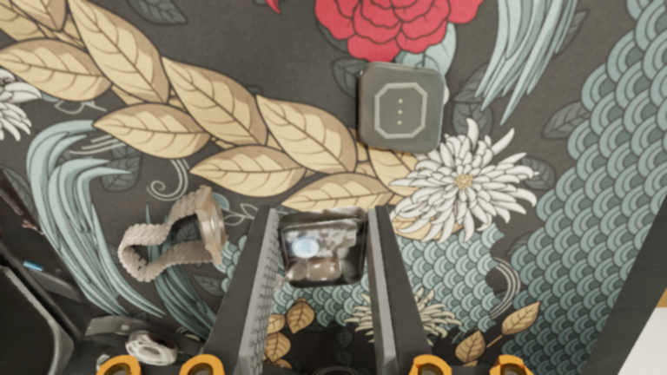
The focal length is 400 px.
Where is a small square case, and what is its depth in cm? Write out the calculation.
Location: (322, 259)
Edges: (280, 250), (366, 244)
Span in the image = √((366 − 280)² + (250 − 244)²) = 86 px
True span ≈ 3.4 cm
Distance from the camera = focal length × true span ÷ span in the image = 400 × 3.4 ÷ 86 = 15.8 cm
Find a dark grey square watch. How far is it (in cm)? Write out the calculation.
Location: (388, 116)
Edges: (395, 150), (404, 64)
Span in the image = √((404 − 395)² + (150 − 64)²) = 86 px
True span ≈ 4.0 cm
Distance from the camera = focal length × true span ÷ span in the image = 400 × 4.0 ÷ 86 = 18.6 cm
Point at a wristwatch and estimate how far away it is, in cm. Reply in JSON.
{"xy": [206, 203], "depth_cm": 19.8}
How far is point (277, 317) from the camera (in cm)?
27.6
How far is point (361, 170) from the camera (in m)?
0.205
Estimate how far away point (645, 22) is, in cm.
16.1
